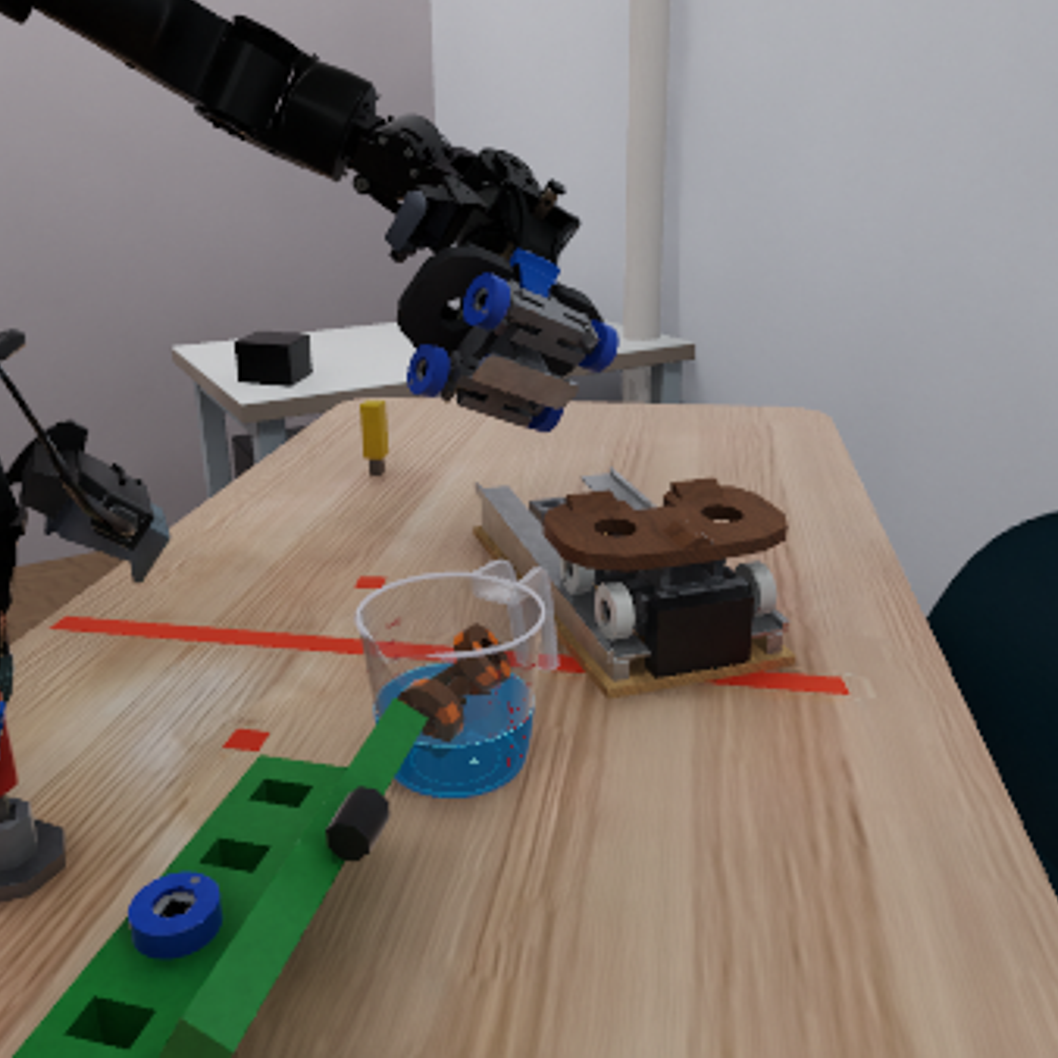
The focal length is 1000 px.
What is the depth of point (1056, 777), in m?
0.595
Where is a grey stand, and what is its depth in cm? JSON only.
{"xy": [39, 846], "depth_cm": 44.5}
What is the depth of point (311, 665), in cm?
61.2
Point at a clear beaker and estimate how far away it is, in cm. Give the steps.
Position in the image: (402, 652)
Opposite edges: (446, 573), (488, 791)
Apparent size = √((488 − 446)² + (791 − 573)²) = 222 px
Actual size ≈ 11.3 cm
Depth = focal length × actual size ÷ apparent size = 1000 × 11.3 ÷ 222 = 50.9 cm
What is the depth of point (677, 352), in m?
2.008
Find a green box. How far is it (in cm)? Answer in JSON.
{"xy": [133, 1003], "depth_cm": 33.3}
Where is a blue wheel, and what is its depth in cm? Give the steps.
Position in the image: (192, 915)
Opposite edges: (129, 915), (222, 915)
Apparent size = 222 − 129 = 93 px
Actual size ≈ 3.2 cm
Depth = focal length × actual size ÷ apparent size = 1000 × 3.2 ÷ 93 = 34.4 cm
